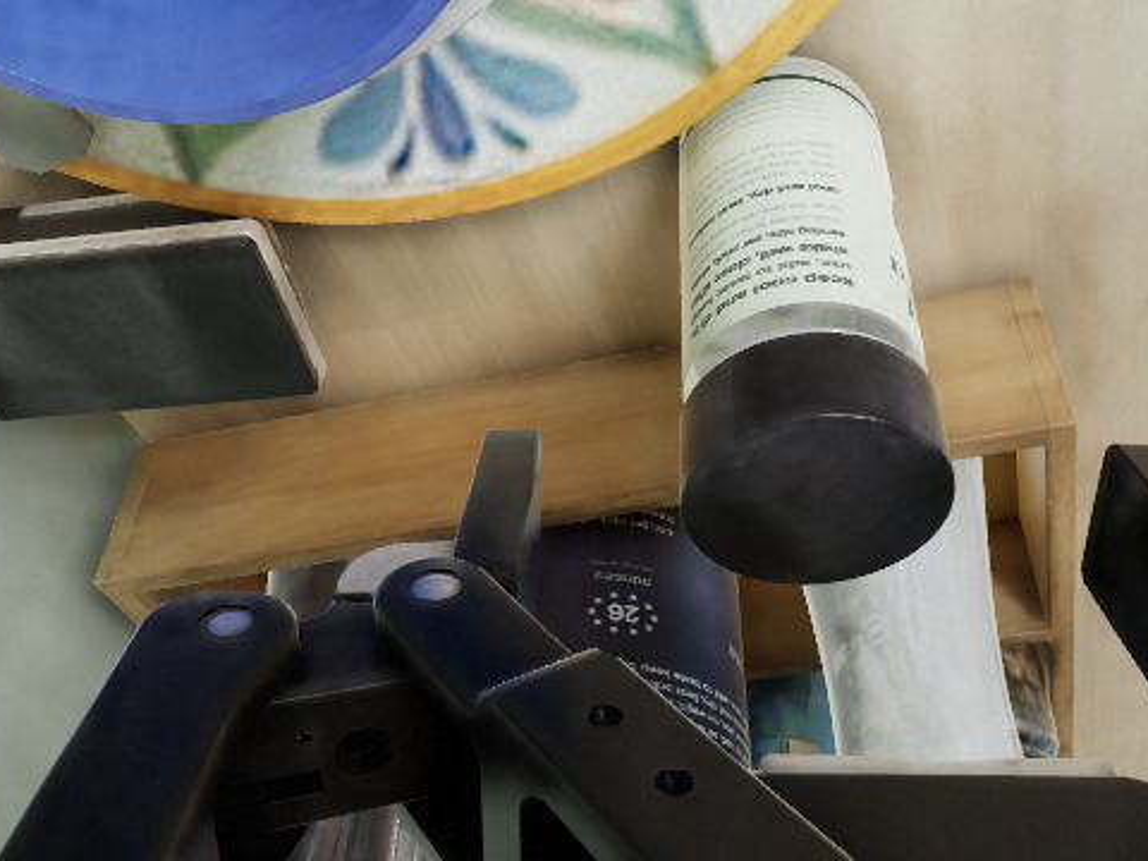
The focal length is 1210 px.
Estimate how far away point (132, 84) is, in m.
0.188
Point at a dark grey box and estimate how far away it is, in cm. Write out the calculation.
Location: (10, 321)
Edge pixels: (98, 196), (116, 410)
Apparent size = √((116 − 98)² + (410 − 196)²) = 215 px
Real size ≈ 5.5 cm
Distance from the camera = focal length × real size ÷ apparent size = 1210 × 5.5 ÷ 215 = 31.0 cm
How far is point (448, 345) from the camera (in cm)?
33.7
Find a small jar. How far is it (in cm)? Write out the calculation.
Location: (811, 190)
Edge pixels: (679, 236), (895, 210)
Apparent size = √((895 − 679)² + (236 − 210)²) = 218 px
Real size ≈ 4.4 cm
Distance from the camera = focal length × real size ÷ apparent size = 1210 × 4.4 ÷ 218 = 24.4 cm
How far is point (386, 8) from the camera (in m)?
0.182
